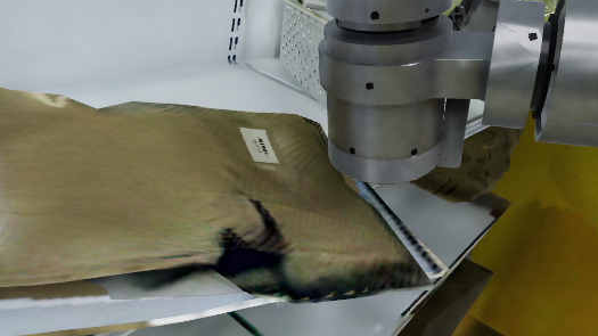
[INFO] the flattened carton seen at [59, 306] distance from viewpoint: 247 mm
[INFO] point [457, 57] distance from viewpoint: 239 mm
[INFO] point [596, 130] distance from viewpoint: 222 mm
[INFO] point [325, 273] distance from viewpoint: 294 mm
